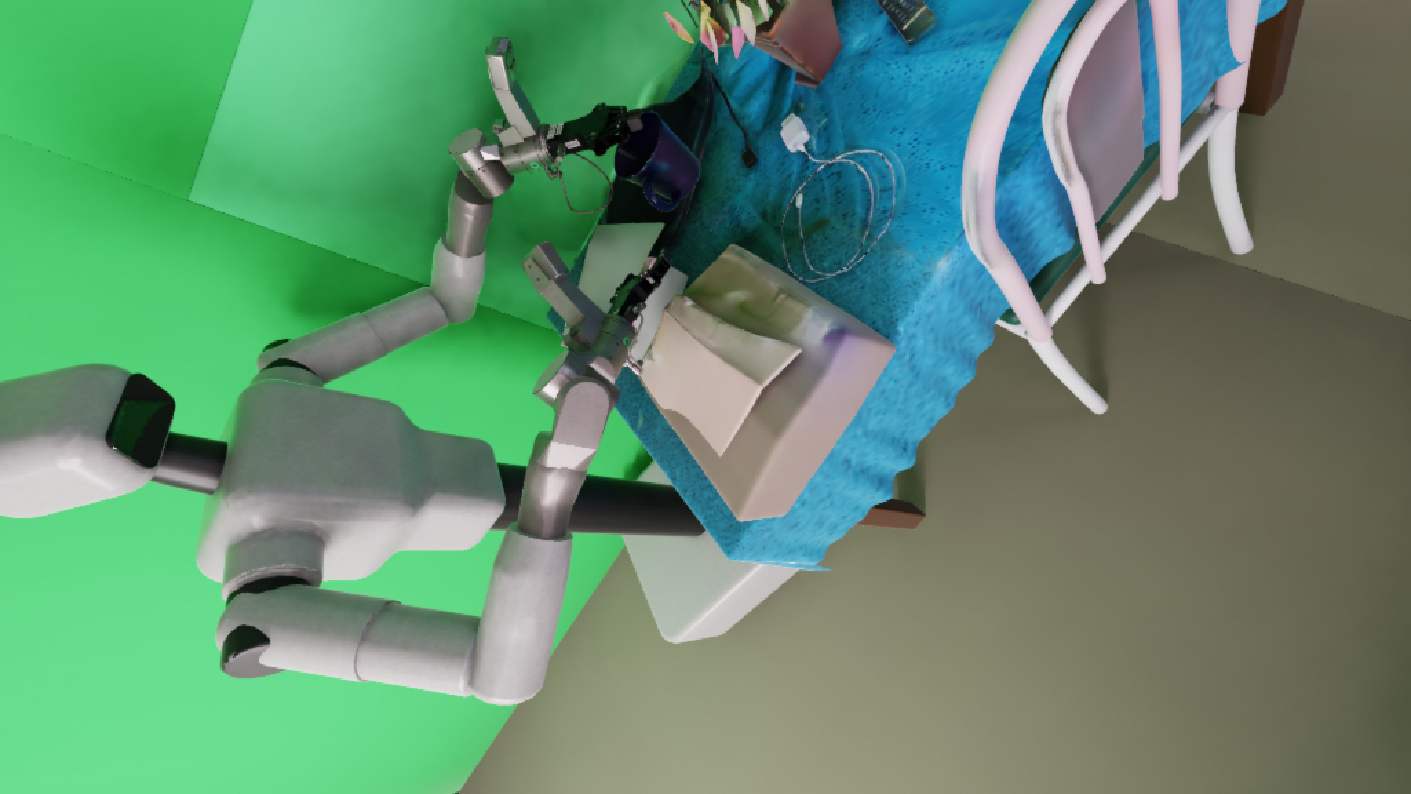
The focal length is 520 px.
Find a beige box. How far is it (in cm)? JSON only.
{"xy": [802, 372], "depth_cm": 61.5}
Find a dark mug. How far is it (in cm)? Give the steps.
Location: (645, 150)
Endpoints: (636, 183), (679, 140)
Apparent span = √((679 − 636)² + (183 − 140)²) = 61 px
Physical span ≈ 8.6 cm
Distance = focal length × physical span ÷ apparent span = 520 × 8.6 ÷ 61 = 73.3 cm
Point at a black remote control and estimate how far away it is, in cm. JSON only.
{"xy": [908, 14], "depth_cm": 72.1}
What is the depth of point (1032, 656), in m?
1.09
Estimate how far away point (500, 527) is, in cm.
98.4
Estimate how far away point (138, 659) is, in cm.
119.3
